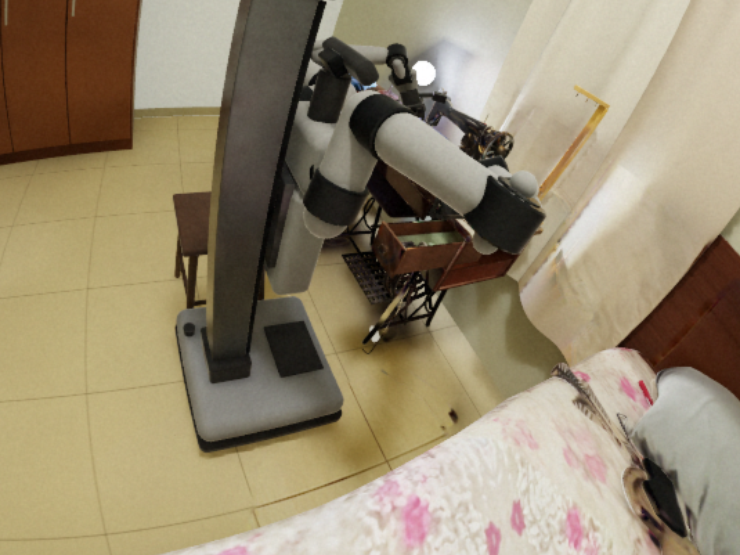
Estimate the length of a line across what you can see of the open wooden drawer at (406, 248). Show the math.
Actual span ≈ 25.2 cm
Opposite edges: (370, 250), (460, 247)
Span in pixels = √((460 − 370)² + (250 − 247)²) = 90 px
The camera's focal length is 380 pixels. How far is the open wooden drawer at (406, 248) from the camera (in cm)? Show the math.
Depth = focal length × actual span / span in pixels = 380 × 25.2 / 90 = 106.4 cm
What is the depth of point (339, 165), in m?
0.558
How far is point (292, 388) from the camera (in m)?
1.121
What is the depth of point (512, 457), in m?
0.594
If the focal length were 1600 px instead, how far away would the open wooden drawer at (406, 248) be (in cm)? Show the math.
Depth = focal length × actual span / span in pixels = 1600 × 25.2 / 90 = 448.0 cm
